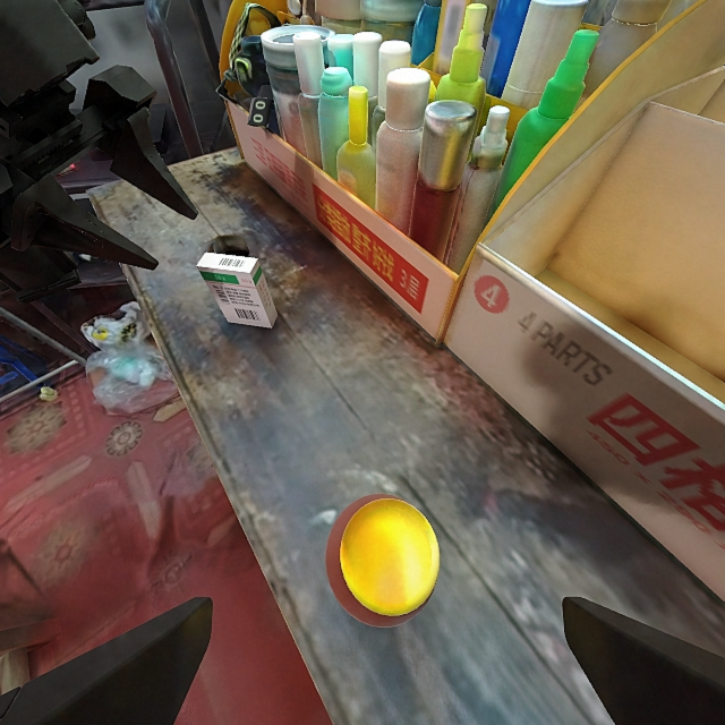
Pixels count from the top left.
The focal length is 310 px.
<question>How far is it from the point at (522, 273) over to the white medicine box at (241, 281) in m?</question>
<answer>~0.235 metres</answer>
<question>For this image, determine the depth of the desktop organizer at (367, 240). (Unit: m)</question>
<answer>~0.342 metres</answer>
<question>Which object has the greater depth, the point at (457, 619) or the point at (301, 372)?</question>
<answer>The point at (301, 372)</answer>
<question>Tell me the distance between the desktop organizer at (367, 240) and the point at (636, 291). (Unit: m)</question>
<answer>~0.265 metres</answer>
